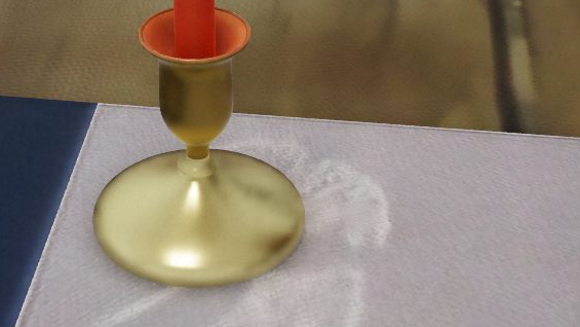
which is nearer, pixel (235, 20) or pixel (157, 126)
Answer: Pixel (235, 20).
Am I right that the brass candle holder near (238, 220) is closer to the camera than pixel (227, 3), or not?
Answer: Yes.
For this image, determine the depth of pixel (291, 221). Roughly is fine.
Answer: Approx. 42 cm.
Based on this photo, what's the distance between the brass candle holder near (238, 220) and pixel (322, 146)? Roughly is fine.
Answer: Approx. 7 cm.
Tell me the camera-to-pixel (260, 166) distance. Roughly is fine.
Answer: Approx. 45 cm.
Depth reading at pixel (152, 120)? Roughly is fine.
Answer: Approx. 48 cm.
